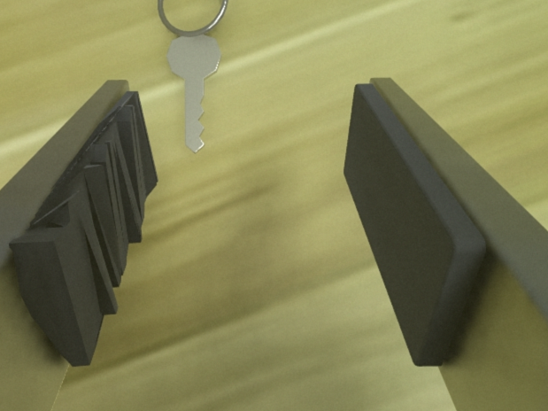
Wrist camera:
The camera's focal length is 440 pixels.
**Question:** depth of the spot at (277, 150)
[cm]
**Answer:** 15.6

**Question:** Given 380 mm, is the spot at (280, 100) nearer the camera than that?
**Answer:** yes

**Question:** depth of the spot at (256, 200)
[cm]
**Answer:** 15.3

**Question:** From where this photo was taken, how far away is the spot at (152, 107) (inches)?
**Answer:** 6.1

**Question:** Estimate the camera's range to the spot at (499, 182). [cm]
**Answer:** 15.9

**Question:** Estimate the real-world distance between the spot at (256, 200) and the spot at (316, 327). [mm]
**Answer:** 47

